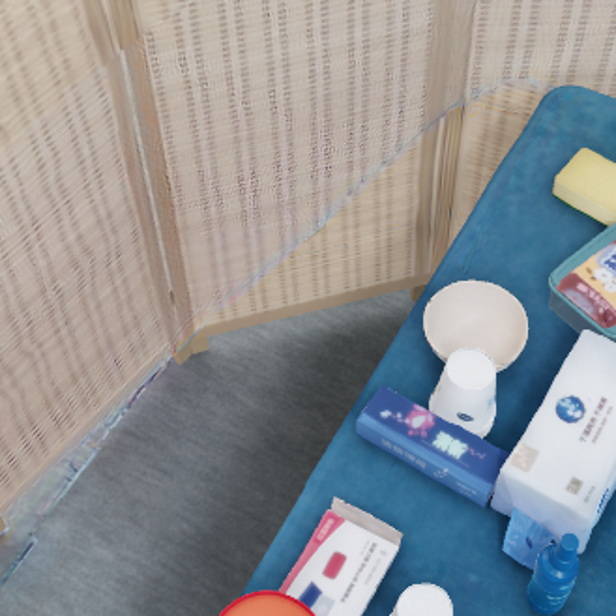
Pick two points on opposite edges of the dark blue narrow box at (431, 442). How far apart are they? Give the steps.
True size ≈ 6.3 cm
Edges: (417, 469), (445, 419)
Apparent size = √((445 - 417)² + (469 - 419)²) = 57 px
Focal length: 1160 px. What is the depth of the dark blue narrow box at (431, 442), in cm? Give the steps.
Distance from the camera = focal length × true size / apparent size = 1160 × 6.3 / 57 = 128.2 cm
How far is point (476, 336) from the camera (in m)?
1.352
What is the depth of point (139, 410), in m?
2.170
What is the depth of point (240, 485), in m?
2.093
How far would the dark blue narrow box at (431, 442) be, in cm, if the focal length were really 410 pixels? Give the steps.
Distance from the camera = focal length × true size / apparent size = 410 × 6.3 / 57 = 45.3 cm
